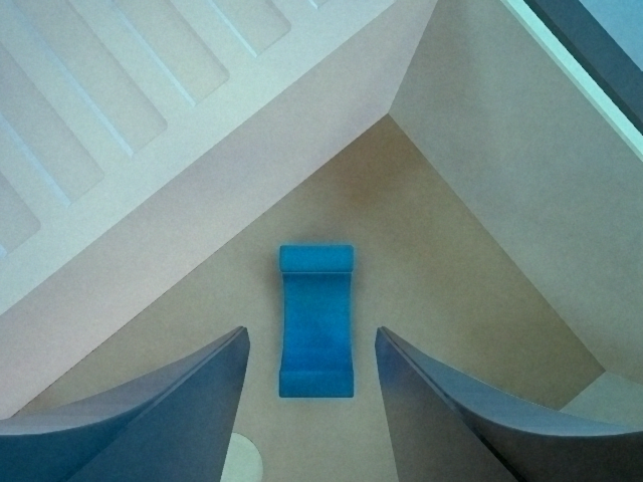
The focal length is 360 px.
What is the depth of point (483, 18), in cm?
9.0
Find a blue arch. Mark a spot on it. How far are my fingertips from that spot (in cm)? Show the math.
Where the fingertips would meet: pixel (312, 334), depth ≈ 12.9 cm
Blue arch: pixel (309, 304), depth ≈ 15.8 cm
Ahead = object depth - fingertip depth = 15.8 - 12.9 = 2.9 cm
Right of the fingertips ≈ -0.2 cm
Down from the fingertips ≈ -0.6 cm
Straight-line distance = √(ahead² + right² + down²) = √(2.9² + (-0.2)² + (-0.6)²) = 3.0 cm
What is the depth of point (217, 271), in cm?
17.0
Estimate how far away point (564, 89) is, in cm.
8.4
